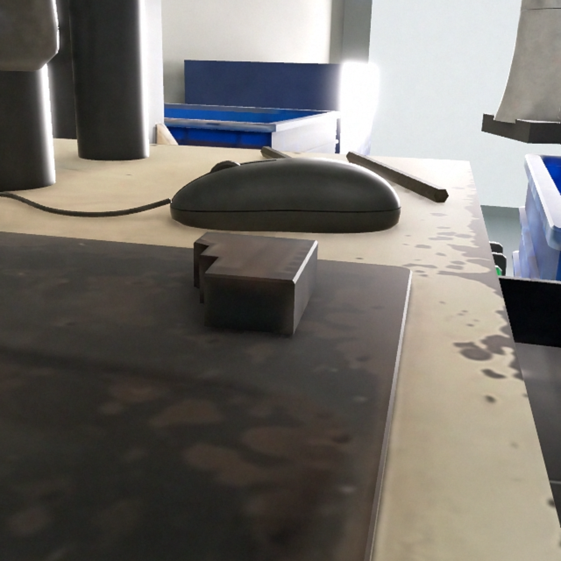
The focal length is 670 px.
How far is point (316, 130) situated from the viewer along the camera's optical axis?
146.1 centimetres

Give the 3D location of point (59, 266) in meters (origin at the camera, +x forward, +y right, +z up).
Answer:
(0.251, -0.084, 0.005)

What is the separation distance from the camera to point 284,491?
121 millimetres

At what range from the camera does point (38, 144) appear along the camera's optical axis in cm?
42.3

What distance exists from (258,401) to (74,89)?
0.479 meters

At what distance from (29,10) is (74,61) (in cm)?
33.5

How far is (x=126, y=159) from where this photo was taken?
0.568 meters

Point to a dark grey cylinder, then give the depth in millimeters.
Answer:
(93, 46), 536 millimeters

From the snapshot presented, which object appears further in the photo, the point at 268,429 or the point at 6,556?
the point at 268,429

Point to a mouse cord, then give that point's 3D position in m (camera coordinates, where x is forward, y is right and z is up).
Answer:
(67, 213), at (0.353, -0.113, 0.036)

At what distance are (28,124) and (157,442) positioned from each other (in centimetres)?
33.4

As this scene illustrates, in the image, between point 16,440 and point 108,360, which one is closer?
point 16,440

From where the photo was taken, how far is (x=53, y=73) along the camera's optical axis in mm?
888

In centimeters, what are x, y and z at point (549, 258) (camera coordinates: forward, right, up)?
(50.6, 20.4, 1.7)

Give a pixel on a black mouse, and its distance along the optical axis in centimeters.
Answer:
(258, 196), 32.9 centimeters

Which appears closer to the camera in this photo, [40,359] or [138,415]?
[138,415]

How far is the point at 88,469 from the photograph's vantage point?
12.6 centimetres

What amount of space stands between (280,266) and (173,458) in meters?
0.081

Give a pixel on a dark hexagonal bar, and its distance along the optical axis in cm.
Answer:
[431, 190], 42.2 cm

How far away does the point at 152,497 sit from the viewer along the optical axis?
11.8 centimetres

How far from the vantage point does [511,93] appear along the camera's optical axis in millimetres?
880

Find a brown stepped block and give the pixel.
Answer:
[264, 279]
